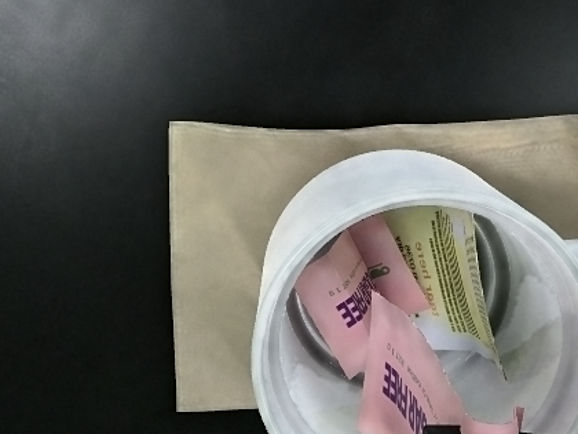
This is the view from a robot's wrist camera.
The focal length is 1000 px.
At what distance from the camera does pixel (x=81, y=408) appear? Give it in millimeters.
376 millimeters
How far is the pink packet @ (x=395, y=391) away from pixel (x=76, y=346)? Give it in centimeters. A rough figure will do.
18 centimeters
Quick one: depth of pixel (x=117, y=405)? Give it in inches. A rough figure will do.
15 inches
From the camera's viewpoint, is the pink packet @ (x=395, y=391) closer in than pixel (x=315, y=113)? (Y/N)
Y
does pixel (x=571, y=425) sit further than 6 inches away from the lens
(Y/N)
Y
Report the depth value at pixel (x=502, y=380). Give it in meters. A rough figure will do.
0.30 meters
